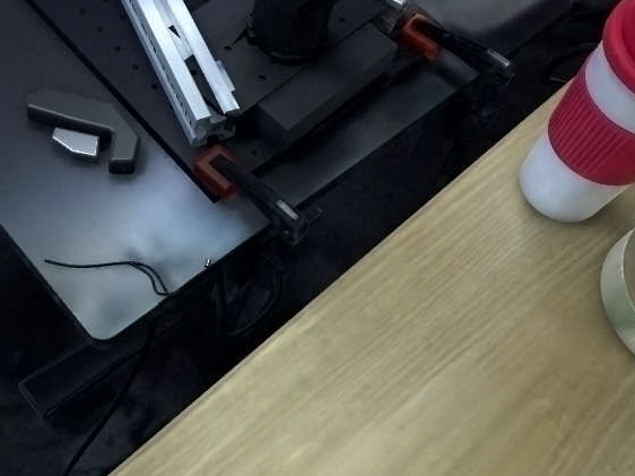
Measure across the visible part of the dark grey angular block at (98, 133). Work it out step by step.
Real span ≈ 10.0 cm
Edges: (25, 106), (139, 148)
Span in pixels = √((139 − 25)² + (148 − 106)²) = 121 px
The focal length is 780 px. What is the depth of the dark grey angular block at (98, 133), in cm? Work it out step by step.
Depth = focal length × real span ÷ span in pixels = 780 × 10.0 ÷ 121 = 64.5 cm
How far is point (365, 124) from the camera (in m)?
0.687
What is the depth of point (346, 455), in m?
0.511
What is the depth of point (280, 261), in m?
0.637
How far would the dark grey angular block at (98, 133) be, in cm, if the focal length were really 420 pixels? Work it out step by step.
Depth = focal length × real span ÷ span in pixels = 420 × 10.0 ÷ 121 = 34.7 cm
